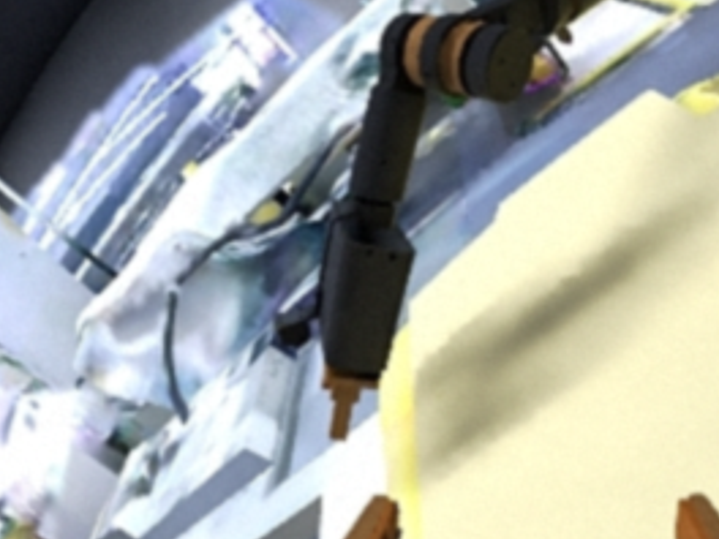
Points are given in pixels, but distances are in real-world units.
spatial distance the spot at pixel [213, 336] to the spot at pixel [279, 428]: 28.4 centimeters
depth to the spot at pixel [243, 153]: 88.4 centimeters
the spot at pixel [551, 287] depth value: 47.4 centimeters
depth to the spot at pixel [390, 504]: 14.8 centimeters
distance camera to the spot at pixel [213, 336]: 102.6 centimeters
